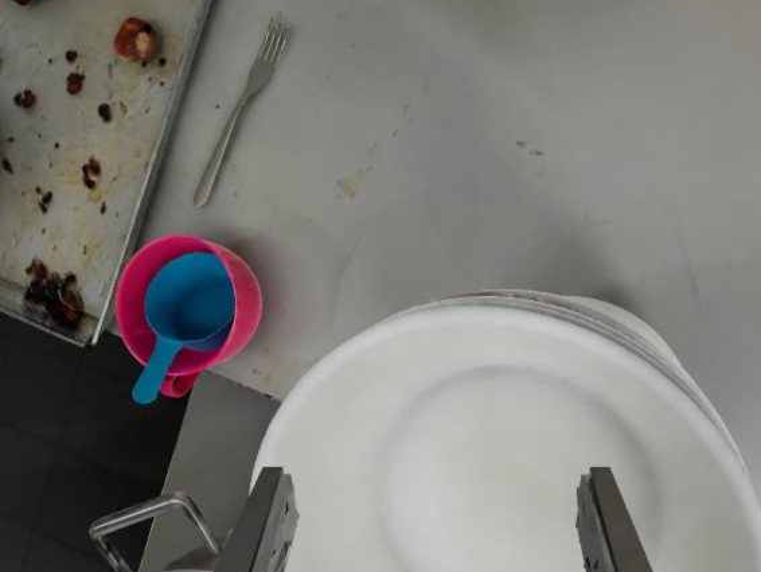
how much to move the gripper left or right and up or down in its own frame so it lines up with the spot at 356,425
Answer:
left: 34 mm, down: 57 mm
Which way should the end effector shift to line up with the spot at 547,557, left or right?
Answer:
right
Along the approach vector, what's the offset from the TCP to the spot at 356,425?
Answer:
95 mm
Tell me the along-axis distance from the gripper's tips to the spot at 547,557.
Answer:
77 mm
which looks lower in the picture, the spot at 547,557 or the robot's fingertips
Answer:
the spot at 547,557
